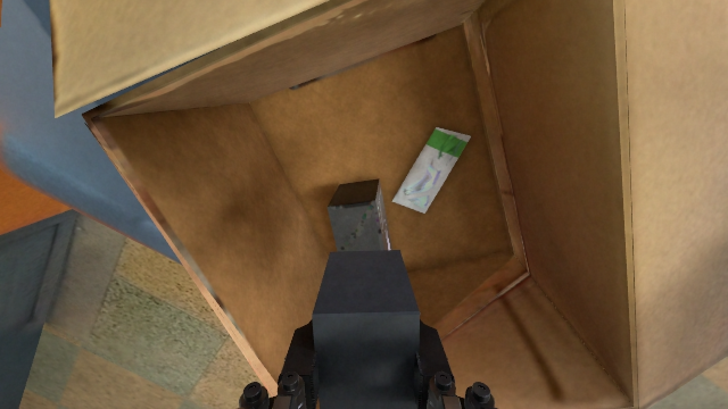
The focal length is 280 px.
Which is at a greater distance from the camera, the dark grey box at 347,217 or the small black box at 346,334?
Options: the small black box | the dark grey box
-> the dark grey box
What's the 3D distance the small black box at 346,334 to the dark grey box at 347,217?
Options: 0.455 m | 0.173 m | 0.281 m
-> 0.281 m
need distance the spot at pixel 237,320 to the spot at pixel 163,143
Options: 0.367 m | 0.258 m | 0.128 m | 0.182 m
-> 0.182 m
Can you tell if the spot at pixel 236,235 is closer to the camera than the spot at pixel 481,259?
Options: No | Yes
-> Yes
Please determine whether the spot at pixel 163,143 is closer to the camera than the spot at pixel 275,318.
Options: Yes | No
-> Yes
